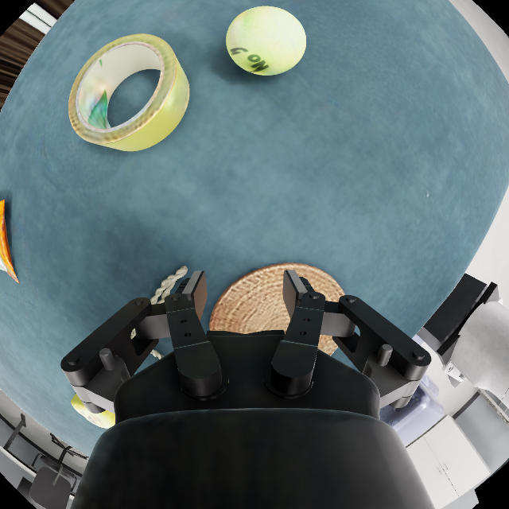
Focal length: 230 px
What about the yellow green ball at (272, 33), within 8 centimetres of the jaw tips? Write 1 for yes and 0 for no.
0
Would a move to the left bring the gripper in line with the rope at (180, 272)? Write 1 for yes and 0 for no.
1
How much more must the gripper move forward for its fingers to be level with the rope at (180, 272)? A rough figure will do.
The rope at (180, 272) is 6 centimetres ahead.
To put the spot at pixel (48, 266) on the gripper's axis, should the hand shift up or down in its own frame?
Shift down.
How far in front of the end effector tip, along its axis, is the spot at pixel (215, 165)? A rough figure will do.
Around 7 centimetres to go.
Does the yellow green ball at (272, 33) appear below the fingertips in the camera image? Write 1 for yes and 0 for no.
0.
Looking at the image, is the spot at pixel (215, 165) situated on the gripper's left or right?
Left, that's it.
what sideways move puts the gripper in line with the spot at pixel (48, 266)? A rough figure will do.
About 25 centimetres to the left, I think.
